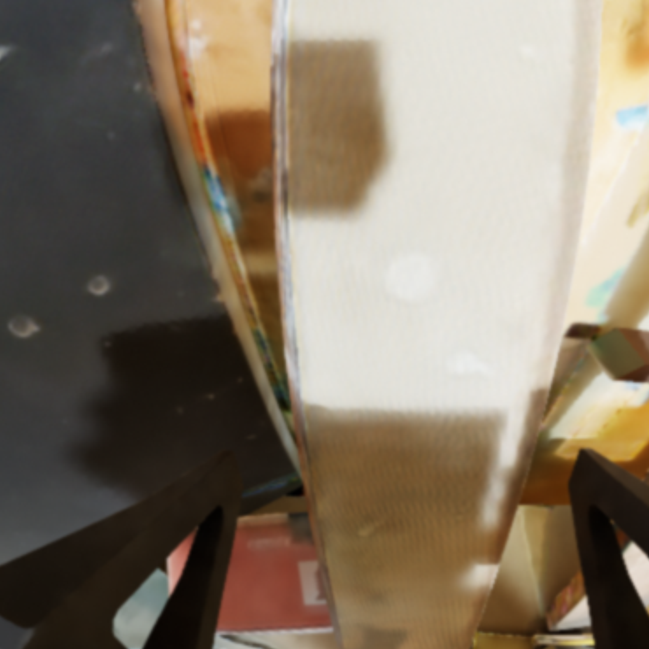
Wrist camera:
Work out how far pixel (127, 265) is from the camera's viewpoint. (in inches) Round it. 5 in
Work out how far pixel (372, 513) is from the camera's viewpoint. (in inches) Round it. 5 in
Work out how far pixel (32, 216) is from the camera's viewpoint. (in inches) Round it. 4 in
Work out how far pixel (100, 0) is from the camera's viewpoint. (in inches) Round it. 3 in
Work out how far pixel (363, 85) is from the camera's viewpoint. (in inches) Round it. 3 in
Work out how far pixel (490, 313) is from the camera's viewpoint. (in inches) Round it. 3 in
